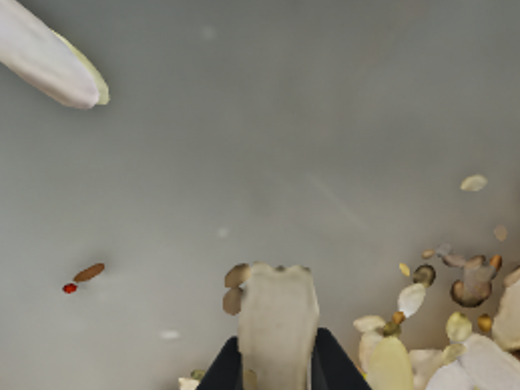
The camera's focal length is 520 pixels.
Counting only the direction the gripper points, the elongated pale flake at x=63, y=81 is ahead of the jaw tips by 5 cm.
For alignment with the elongated pale flake at x=63, y=81, the direction of travel is left.
